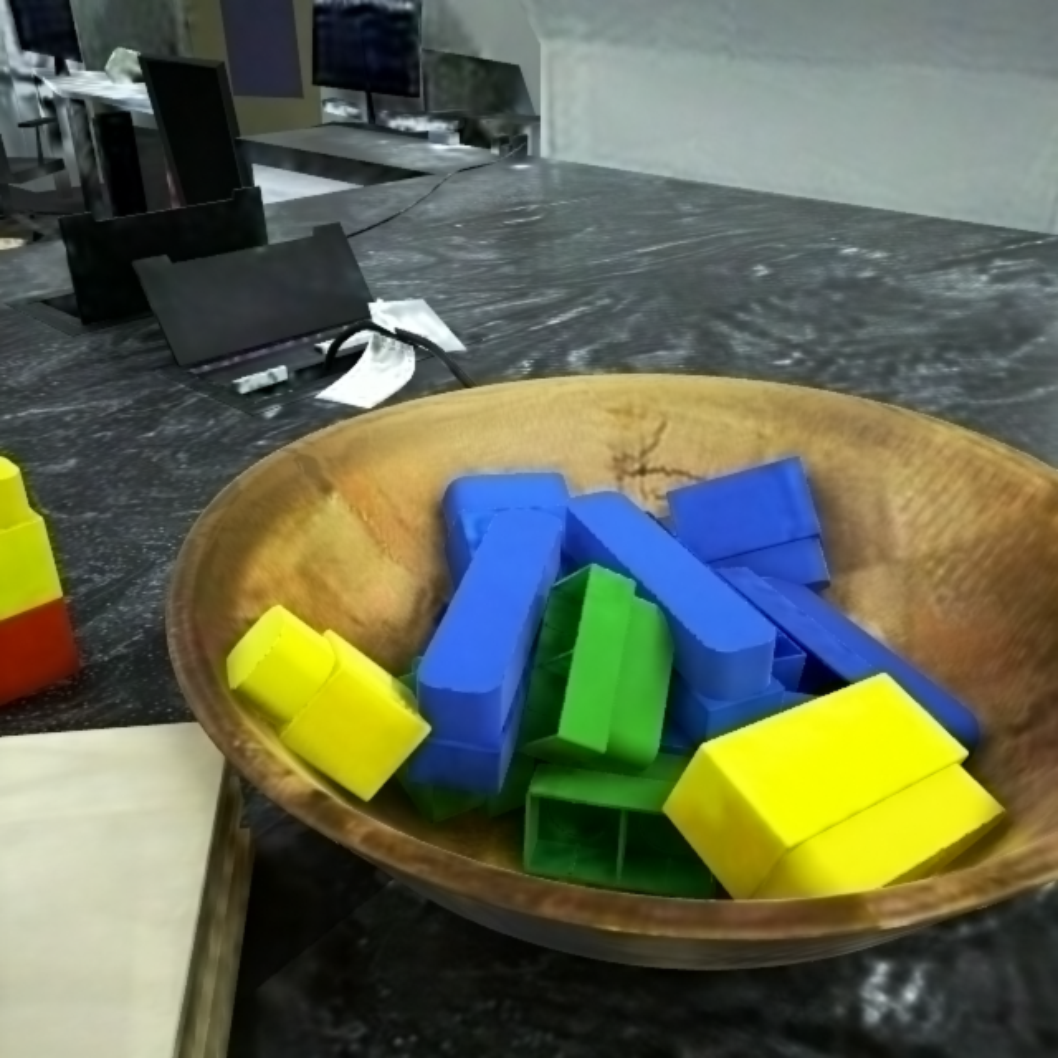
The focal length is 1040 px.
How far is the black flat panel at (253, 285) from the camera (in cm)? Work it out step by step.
Real size ≈ 8.1 cm
Edges: (244, 249), (269, 343)
Size in pixels = √((269 - 244)² + (343 - 249)²) = 97 px
Distance from the camera = focal length · real size / size in pixels = 1040 · 8.1 / 97 = 86.8 cm
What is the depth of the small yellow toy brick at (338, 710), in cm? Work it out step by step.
Real size ≈ 6.4 cm
Edges: (241, 638), (404, 760)
Size in pixels = √((404 - 241)² + (760 - 638)²) = 204 px
Distance from the camera = focal length · real size / size in pixels = 1040 · 6.4 / 204 = 32.6 cm
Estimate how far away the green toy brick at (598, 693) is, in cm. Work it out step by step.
Real size ≈ 6.5 cm
Edges: (583, 762), (624, 577)
Size in pixels = √((624 - 583)² + (762 - 577)²) = 189 px
Distance from the camera = focal length · real size / size in pixels = 1040 · 6.5 / 189 = 35.8 cm
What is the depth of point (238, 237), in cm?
97.9
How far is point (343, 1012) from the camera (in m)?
0.31
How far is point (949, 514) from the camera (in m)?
0.46
